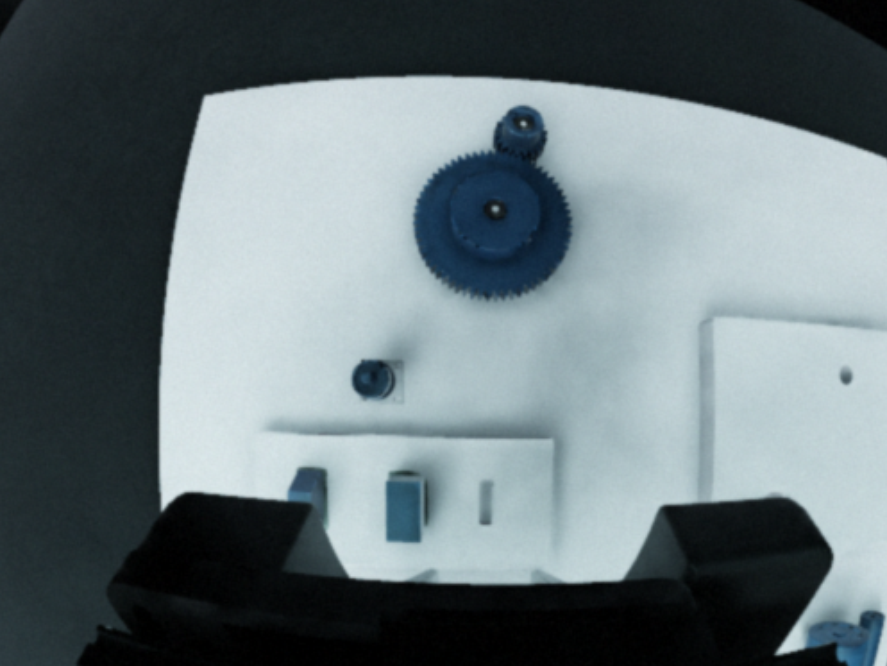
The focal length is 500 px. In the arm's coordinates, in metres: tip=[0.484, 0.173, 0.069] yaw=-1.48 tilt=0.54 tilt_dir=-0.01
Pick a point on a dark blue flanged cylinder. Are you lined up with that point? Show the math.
Dark blue flanged cylinder: at (369, 382)
Spot straight below the gripper: (481, 557)
Offset right in the image ≈ -0.038 m
Offset up in the image ≈ 0.065 m
Image right, in the arm's axes = (cos(yaw), sin(yaw)) = (cos(-1.48), sin(-1.48)) = (0.091, -0.996)
Image up, in the arm's axes = (-sin(yaw), cos(yaw)) = (0.996, 0.091)
Move = offset right × image right + offset up × image up = -0.038 × (0.091, -0.996) + 0.065 × (0.996, 0.091) = (0.061, 0.044) m
Target = tip + move = (0.484, 0.173) + (0.061, 0.044) = (0.545, 0.217) m
Distance to move = √(0.061² + 0.044²) = 0.075 m
Lined up (within 0.02 m)? 0.075 ≥ 0.02, so no
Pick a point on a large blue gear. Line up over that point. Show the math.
Large blue gear: at (524, 264)
Spot straight below the gripper: (481, 557)
Offset right in the image ≈ 0.015 m
Offset up in the image ≈ 0.111 m
Image right, in the arm's axes = (cos(yaw), sin(yaw)) = (cos(-1.48), sin(-1.48)) = (0.091, -0.996)
Image up, in the arm's axes = (-sin(yaw), cos(yaw)) = (0.996, 0.091)
Move = offset right × image right + offset up × image up = 0.015 × (0.091, -0.996) + 0.111 × (0.996, 0.091) = (0.112, -0.005) m
Target = tip + move = (0.484, 0.173) + (0.112, -0.005) = (0.596, 0.168) m
Distance to move = √(0.112² + (-0.005)²) = 0.112 m
Lined up to begin with (within 0.02 m)? 0.112 ≥ 0.02, so no
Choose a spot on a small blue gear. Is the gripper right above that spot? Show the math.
Small blue gear: at (517, 136)
Spot straight below the gripper: (481, 557)
Offset right in the image ≈ 0.012 m
Offset up in the image ≈ 0.162 m
Image right, in the arm's axes = (cos(yaw), sin(yaw)) = (cos(-1.48), sin(-1.48)) = (0.091, -0.996)
Image up, in the arm's axes = (-sin(yaw), cos(yaw)) = (0.996, 0.091)
Move = offset right × image right + offset up × image up = 0.012 × (0.091, -0.996) + 0.162 × (0.996, 0.091) = (0.162, 0.003) m
Target = tip + move = (0.484, 0.173) + (0.162, 0.003) = (0.646, 0.176) m
Distance to move = √(0.162² + 0.003²) = 0.162 m
Lined up (within 0.02 m)? 0.162 ≥ 0.02, so no
